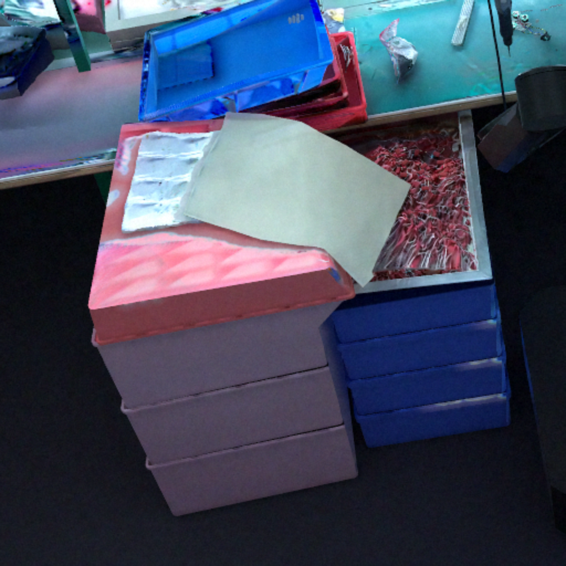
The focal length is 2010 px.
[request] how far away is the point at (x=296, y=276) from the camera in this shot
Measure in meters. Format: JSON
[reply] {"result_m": 4.27}
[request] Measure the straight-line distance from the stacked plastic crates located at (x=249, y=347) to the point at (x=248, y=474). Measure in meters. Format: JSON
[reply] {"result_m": 0.54}
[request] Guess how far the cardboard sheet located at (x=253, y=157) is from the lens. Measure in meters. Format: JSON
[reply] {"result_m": 4.46}
